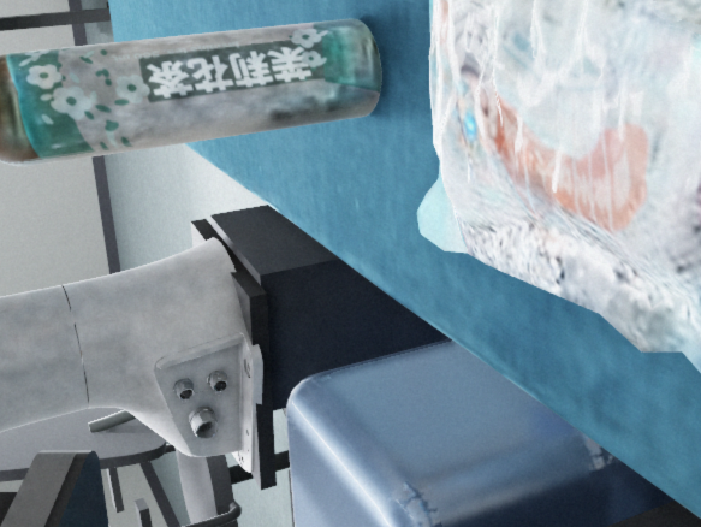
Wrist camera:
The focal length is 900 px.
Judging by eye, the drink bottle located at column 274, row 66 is 17.6 inches from the camera.
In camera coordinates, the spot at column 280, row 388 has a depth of 32.0 inches.
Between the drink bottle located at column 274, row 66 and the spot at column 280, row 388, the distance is 16.6 inches.
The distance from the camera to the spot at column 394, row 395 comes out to 25.9 inches.
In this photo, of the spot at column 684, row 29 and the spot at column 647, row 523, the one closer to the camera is the spot at column 684, row 29.
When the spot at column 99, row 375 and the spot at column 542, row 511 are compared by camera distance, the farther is the spot at column 99, row 375.
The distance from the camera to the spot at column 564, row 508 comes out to 22.8 inches.
